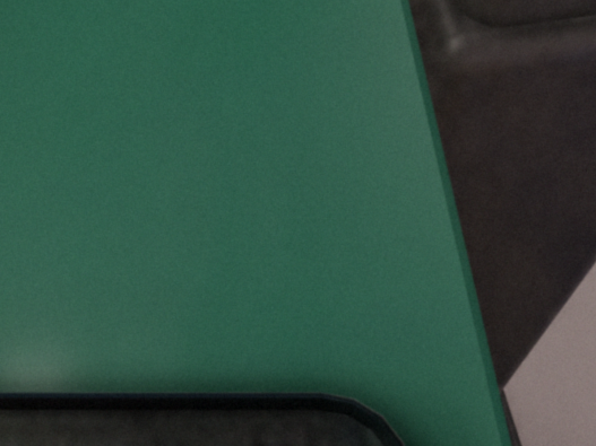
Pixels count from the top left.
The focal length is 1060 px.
### So how far is the surface at column 499, row 6 from the surface at column 26, row 431 (mm)?
They're about 244 mm apart.

### How far is the surface at column 48, row 246 located from the surface at column 19, row 82 (mm)?
roughly 29 mm

### Depth to the surface at column 212, row 133, please. [mm]
I'd estimate 161 mm.

### need distance the surface at column 70, row 256 to the surface at column 282, row 213
[mm]
About 31 mm apart.

### Give the depth of the surface at column 282, row 213 relative to the camera. [mm]
The surface at column 282, row 213 sits about 155 mm away.

### Give me the depth of the surface at column 48, row 246. [mm]
It's roughly 149 mm from the lens.

### From the camera's point of view, which is nearer: the surface at column 70, row 256 or the surface at column 26, row 431?
That's the surface at column 26, row 431.

### So how far away from us is the surface at column 19, row 82 in this picture (mm)?
Approximately 163 mm.

